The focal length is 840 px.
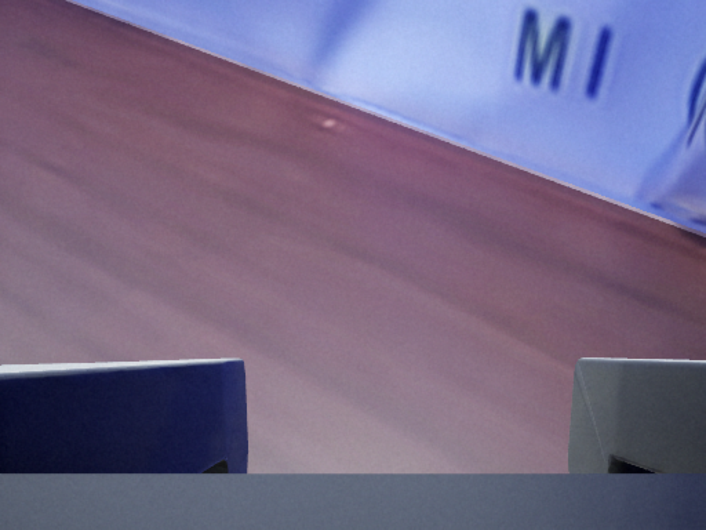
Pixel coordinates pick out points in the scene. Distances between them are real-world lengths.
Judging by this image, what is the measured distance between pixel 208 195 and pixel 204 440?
0.244 metres

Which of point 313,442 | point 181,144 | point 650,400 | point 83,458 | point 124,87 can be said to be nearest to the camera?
point 83,458

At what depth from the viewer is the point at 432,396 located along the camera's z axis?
24.4cm

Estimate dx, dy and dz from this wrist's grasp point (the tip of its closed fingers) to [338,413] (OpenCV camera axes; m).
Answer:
(-0.011, 0.025, 0.143)

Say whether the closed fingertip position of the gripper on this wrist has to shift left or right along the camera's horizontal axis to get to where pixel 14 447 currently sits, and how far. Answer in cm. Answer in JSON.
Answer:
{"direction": "left", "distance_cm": 2.2}

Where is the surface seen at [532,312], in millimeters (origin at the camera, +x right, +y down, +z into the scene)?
(56, 15, 262)

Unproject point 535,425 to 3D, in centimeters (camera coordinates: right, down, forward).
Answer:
(5.1, 4.5, 23.5)

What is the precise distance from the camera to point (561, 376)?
24.5cm

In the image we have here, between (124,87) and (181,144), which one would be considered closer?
(181,144)

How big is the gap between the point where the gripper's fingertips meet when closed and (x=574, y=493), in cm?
8.2

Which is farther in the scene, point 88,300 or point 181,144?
point 181,144

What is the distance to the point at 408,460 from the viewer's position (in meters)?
0.231

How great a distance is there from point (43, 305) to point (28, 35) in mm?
177

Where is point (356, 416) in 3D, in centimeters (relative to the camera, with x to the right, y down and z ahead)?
(0.1, 4.4, 24.2)

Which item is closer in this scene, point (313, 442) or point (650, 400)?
point (650, 400)

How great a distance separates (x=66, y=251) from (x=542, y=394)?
17.1cm

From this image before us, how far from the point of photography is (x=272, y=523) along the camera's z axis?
0.71 inches

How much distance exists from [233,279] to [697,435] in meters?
0.226

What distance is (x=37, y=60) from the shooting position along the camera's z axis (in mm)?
382

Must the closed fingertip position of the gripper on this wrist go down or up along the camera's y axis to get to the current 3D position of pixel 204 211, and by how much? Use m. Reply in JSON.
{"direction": "up", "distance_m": 0.037}

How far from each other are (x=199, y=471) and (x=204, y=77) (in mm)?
311

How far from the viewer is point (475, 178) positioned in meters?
0.305

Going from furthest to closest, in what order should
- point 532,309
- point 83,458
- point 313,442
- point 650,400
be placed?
point 532,309
point 313,442
point 650,400
point 83,458

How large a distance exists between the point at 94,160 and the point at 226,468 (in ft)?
0.877

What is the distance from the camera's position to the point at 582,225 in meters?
0.285

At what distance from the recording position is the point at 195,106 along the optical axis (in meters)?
0.349

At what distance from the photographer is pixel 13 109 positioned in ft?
1.173
